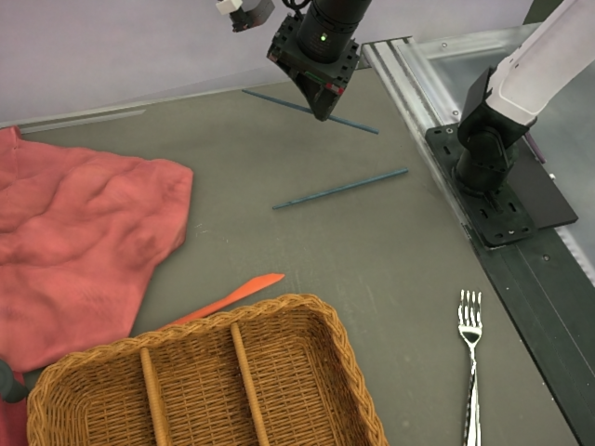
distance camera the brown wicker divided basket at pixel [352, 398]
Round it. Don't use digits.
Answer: Forty-eight centimetres
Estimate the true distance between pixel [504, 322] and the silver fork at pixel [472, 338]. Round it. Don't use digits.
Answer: Five centimetres
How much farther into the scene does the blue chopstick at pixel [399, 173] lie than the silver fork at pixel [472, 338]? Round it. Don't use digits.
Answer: Thirteen centimetres
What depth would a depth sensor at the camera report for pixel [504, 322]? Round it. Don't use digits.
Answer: Fifty-eight centimetres
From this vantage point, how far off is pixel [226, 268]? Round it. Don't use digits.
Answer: Sixty-one centimetres
